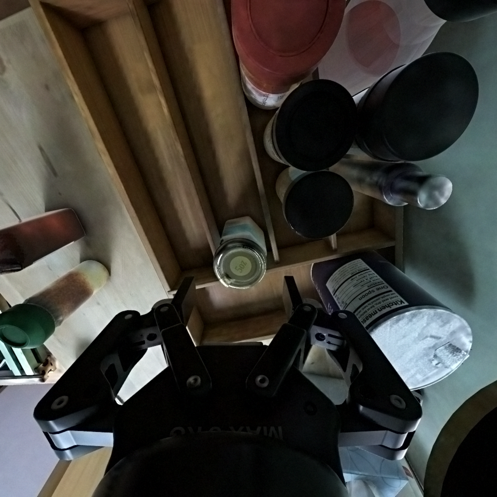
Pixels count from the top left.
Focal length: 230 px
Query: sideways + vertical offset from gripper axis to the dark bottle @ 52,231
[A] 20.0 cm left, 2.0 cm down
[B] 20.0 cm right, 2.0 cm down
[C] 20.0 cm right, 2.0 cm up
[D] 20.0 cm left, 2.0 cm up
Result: D
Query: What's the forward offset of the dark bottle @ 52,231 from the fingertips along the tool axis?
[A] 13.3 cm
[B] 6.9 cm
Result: B
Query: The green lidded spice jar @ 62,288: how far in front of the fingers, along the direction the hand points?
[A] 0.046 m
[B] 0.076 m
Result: A
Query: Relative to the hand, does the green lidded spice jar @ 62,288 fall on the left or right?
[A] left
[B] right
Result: A
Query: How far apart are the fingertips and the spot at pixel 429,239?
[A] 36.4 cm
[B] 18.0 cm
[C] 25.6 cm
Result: B
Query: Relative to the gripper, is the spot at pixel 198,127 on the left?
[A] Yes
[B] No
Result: A
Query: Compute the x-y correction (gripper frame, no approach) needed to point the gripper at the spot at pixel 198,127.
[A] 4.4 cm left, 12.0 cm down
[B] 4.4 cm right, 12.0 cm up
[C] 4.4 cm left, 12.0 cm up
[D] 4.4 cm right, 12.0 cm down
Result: C
